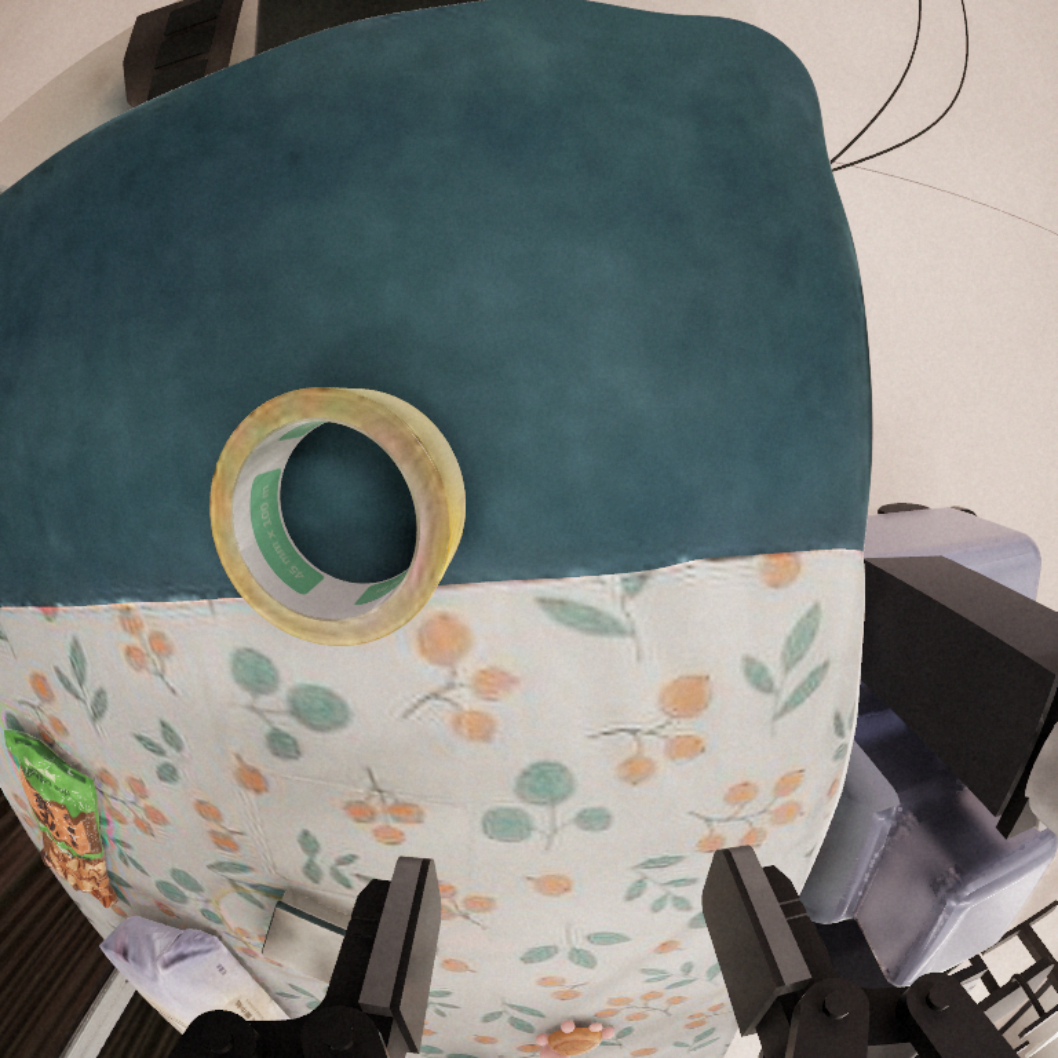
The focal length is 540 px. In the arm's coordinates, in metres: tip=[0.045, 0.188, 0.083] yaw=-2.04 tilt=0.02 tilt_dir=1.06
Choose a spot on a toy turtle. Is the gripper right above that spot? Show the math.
Toy turtle: pixel (590, 1040)
Spot straight below the gripper: (556, 616)
Error right in the picture ≈ 0.044 m
Error up in the picture ≈ -0.424 m
Picture right, in the arm's axes = (cos(yaw), sin(yaw)) = (cos(-2.04), sin(-2.04)) = (-0.452, -0.892)
Picture up, in the arm's axes = (-sin(yaw), cos(yaw)) = (0.892, -0.452)
Move = error right * picture right + error up * picture up = 0.044 * (-0.452, -0.892) + (-0.424) * (0.892, -0.452) = (-0.398, 0.152) m
New position = tip + move = (0.045, 0.188) + (-0.398, 0.152) = (-0.353, 0.340) m
Length of the move = sqrt((-0.398)^2 + 0.152^2) = 0.426 m
Lined up (within 0.02 m)? 0.426 >= 0.02, so no
